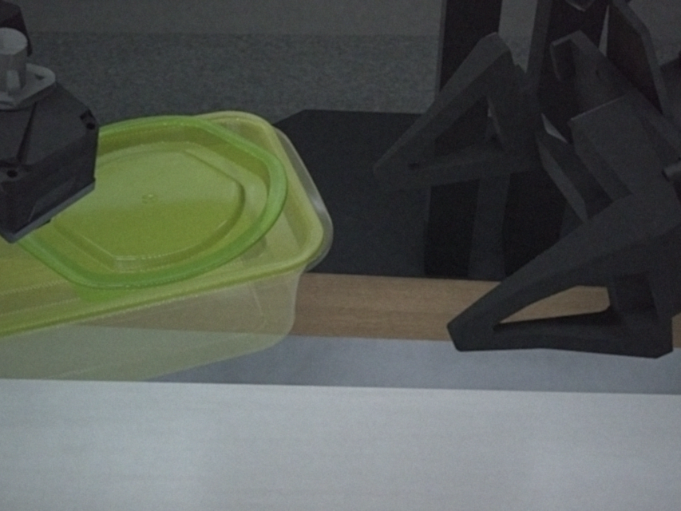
At what distance from the camera does the spot at pixel (509, 76) appear? approximately 1.3 ft
At what distance from the camera does the spot at pixel (175, 8) appear? approximately 6.8 ft
At what distance from the camera does the spot at pixel (227, 6) appear? approximately 6.9 ft
At what distance from the camera does the spot at pixel (488, 259) appear? approximately 3.5 ft
At what distance from the camera does the spot at pixel (57, 63) appear? approximately 6.2 ft
At what distance from the camera does the spot at pixel (598, 231) appear? approximately 1.0 ft
In the actual world, the spot at pixel (57, 63) is how far from the spot at pixel (488, 259)? approximately 3.9 ft
Depth to the spot at pixel (671, 10), please. approximately 6.8 ft
